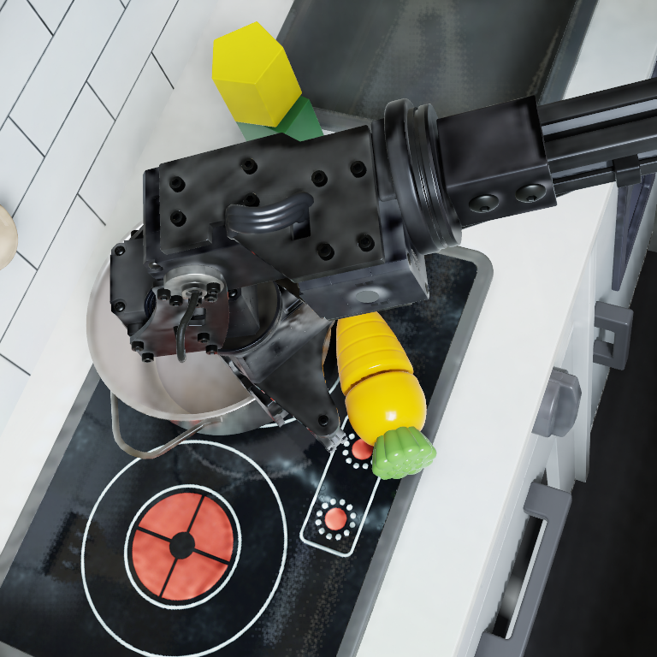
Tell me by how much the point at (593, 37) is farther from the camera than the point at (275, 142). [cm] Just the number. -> 26.2
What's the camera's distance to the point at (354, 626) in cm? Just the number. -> 46.2
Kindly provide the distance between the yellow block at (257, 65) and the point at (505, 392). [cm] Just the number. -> 20.8
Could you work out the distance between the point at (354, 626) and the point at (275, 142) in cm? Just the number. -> 25.5
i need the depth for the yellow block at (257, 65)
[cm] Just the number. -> 50.9
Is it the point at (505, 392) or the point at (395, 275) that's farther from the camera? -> point at (505, 392)
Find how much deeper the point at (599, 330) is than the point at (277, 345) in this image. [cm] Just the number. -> 39.9
